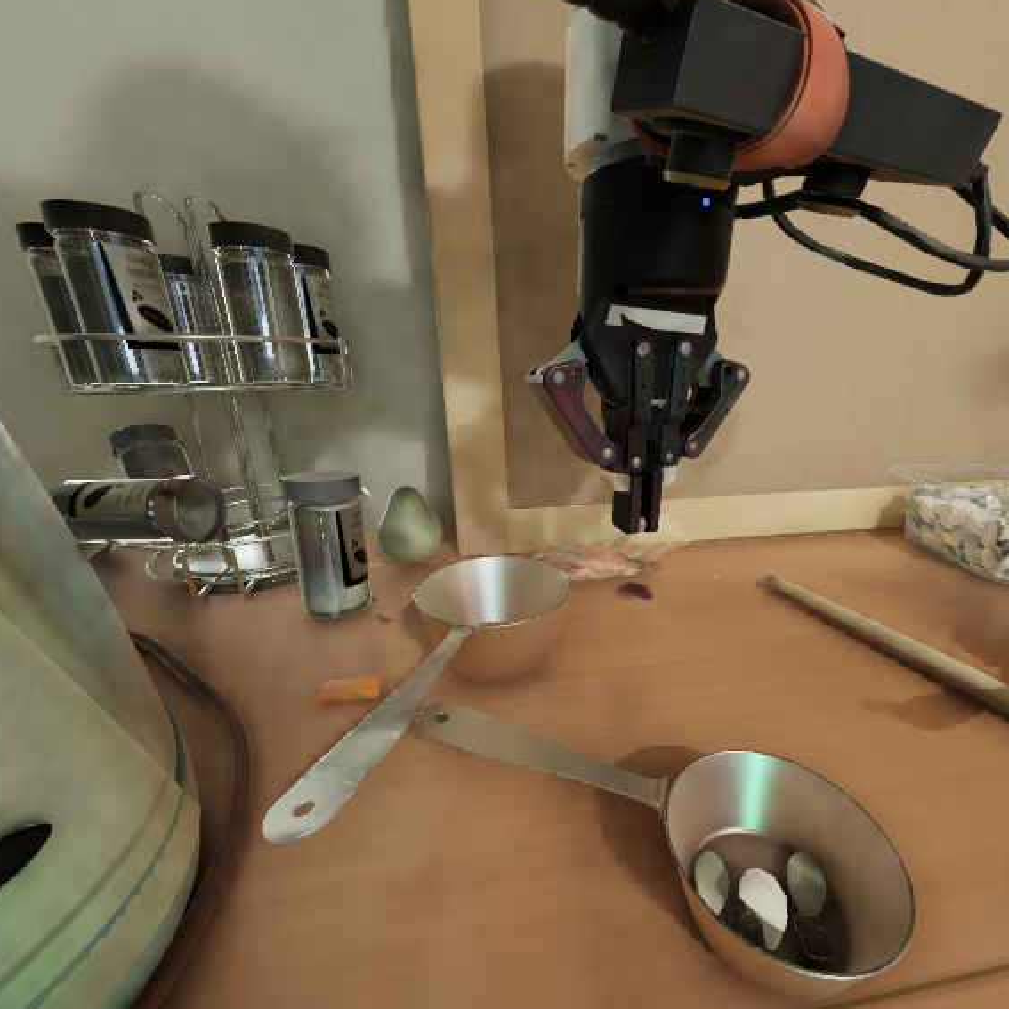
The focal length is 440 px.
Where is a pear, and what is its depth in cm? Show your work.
Pixel: (403, 536)
Opposite edges: (387, 503), (427, 558)
Span in pixels = sqrt((427 - 387)^2 + (558 - 503)^2) = 68 px
True span ≈ 5.4 cm
Distance from the camera = focal length * true span / span in pixels = 440 * 5.4 / 68 = 34.9 cm
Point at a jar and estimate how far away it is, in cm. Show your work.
Pixel: (344, 557)
Opposite edges: (320, 471), (338, 617)
Span in pixels = sqrt((338 - 320)^2 + (617 - 471)^2) = 147 px
True span ≈ 9.4 cm
Distance from the camera = focal length * true span / span in pixels = 440 * 9.4 / 147 = 28.1 cm
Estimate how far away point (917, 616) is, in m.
0.29
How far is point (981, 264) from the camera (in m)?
0.17
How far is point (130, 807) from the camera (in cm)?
10.6
